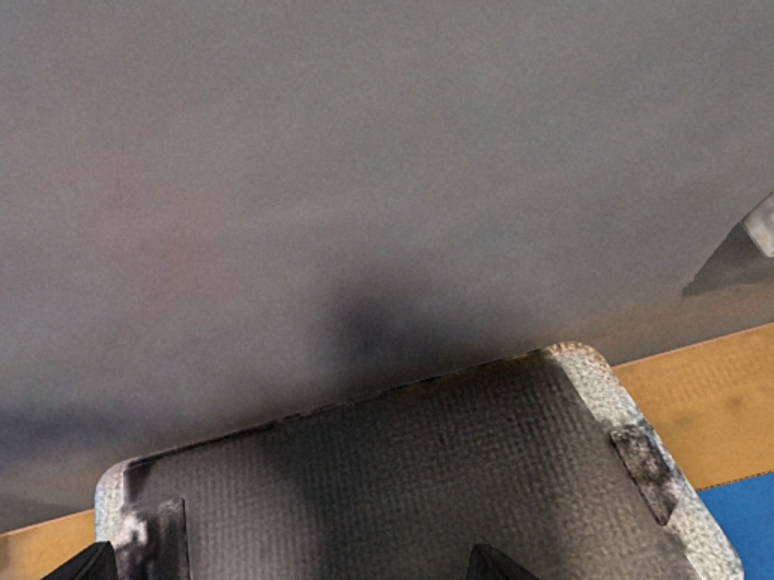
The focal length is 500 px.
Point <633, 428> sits 0.099m from the gripper's fingertips.
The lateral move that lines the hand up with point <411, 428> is 0.033m right.
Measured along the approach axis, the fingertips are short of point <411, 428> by 0.051m.
